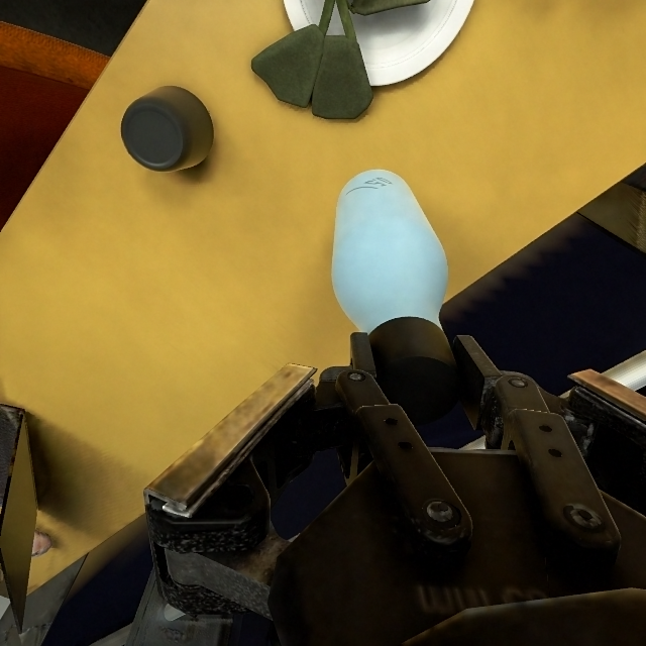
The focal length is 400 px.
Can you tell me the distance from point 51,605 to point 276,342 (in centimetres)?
157.5

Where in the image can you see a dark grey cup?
[172, 144]

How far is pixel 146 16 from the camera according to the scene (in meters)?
0.380

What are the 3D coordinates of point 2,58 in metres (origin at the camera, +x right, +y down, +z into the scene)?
(-0.328, -0.271, 0.412)

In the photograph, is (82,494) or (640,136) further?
(82,494)

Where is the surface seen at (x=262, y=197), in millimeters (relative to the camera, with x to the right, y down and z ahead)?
(-70, -146, 469)

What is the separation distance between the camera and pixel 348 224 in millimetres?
253

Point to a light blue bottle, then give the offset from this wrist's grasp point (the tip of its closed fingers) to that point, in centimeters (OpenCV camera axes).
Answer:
[403, 260], offset (0.5, -4.4, 3.0)

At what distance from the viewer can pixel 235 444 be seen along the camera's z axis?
0.088 meters

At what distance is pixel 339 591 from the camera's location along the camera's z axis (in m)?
0.064

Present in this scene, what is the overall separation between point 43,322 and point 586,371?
2.149ft

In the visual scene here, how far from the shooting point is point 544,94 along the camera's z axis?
1.331ft

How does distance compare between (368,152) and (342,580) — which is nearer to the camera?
(342,580)

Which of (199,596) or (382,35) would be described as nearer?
(199,596)

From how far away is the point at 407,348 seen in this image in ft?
0.485

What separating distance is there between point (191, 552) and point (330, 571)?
0.028m

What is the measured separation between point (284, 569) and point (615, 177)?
54.2 cm

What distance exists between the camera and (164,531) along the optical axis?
7.5 cm

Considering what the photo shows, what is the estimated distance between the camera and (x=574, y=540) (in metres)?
0.067
